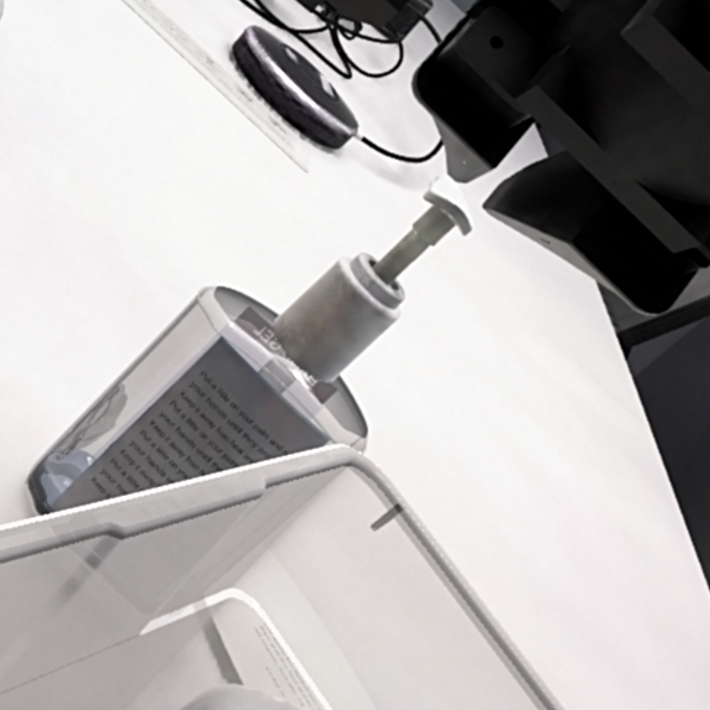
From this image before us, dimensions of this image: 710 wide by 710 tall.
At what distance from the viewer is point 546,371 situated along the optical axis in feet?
3.686

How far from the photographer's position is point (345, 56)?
1.463m

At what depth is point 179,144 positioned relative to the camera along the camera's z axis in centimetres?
80.6

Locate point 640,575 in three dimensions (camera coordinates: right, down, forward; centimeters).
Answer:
(19.6, 15.2, 90.1)

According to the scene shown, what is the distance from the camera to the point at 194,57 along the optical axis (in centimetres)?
98.0

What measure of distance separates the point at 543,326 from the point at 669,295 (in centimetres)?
95.6

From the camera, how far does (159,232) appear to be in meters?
0.674

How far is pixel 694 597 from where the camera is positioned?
96.5cm

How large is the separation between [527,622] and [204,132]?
1.317 ft

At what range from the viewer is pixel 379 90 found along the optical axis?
1524 mm

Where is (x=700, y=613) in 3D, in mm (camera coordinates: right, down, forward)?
(248, 186, 946)

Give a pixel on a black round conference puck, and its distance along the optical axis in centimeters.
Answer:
[313, 107], 105.1 centimeters

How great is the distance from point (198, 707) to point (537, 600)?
53.8 cm

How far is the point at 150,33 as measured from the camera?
941 millimetres

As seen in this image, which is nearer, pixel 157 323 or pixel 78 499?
pixel 78 499

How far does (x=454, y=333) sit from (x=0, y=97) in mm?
452
